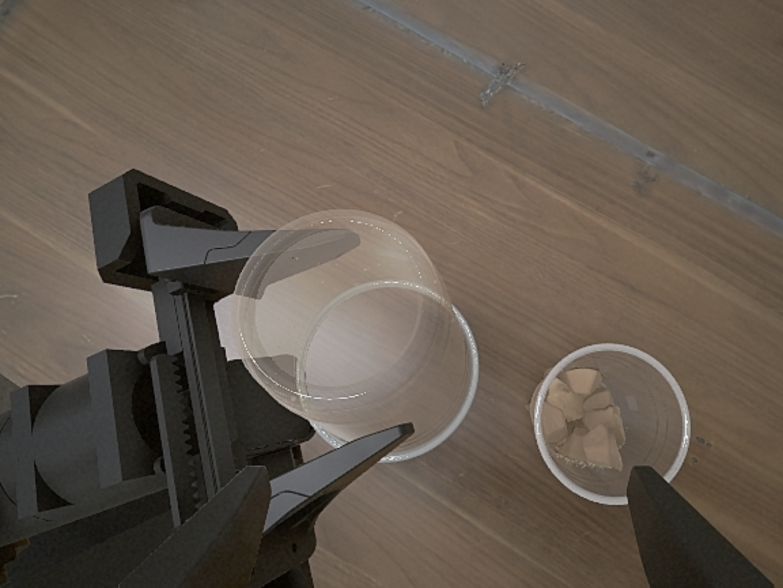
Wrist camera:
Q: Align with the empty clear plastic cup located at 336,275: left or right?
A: left
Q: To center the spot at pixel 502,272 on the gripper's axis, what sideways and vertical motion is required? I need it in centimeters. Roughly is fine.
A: 4 centimeters right, 10 centimeters down
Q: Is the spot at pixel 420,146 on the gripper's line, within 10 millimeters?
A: nope
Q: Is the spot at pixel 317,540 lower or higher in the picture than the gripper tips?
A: lower
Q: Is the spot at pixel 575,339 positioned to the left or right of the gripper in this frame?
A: right
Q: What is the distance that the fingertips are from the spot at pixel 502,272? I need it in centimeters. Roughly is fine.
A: 33 centimeters
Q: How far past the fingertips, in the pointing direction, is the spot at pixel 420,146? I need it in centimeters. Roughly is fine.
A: 39 centimeters
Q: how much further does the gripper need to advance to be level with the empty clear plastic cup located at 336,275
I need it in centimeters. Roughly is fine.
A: 5 centimeters
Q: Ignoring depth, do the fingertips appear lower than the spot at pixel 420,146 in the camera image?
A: yep
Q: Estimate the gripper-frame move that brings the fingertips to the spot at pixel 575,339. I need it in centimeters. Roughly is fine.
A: 11 centimeters right, 14 centimeters down, 28 centimeters forward
